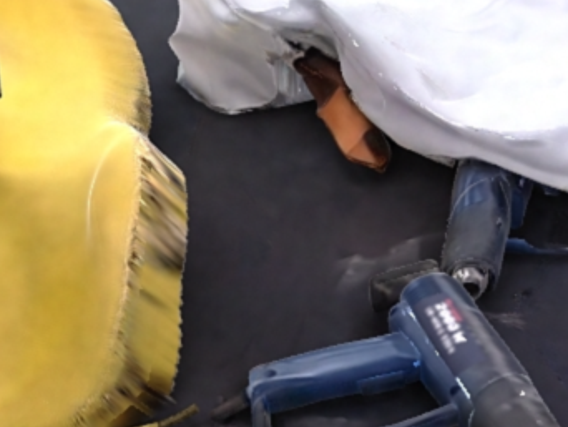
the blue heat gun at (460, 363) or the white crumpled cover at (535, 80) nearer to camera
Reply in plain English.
The blue heat gun is nearer.

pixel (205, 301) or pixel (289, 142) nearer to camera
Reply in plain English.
Pixel (205, 301) is nearer.

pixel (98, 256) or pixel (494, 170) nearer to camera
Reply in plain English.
Pixel (98, 256) is nearer.

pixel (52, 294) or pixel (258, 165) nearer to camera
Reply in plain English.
Pixel (52, 294) is nearer.

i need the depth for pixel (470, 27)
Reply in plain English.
The depth is 113.3cm.

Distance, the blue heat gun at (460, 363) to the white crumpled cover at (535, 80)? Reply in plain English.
I'd say 39.8cm.

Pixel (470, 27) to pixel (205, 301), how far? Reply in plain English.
46.4cm

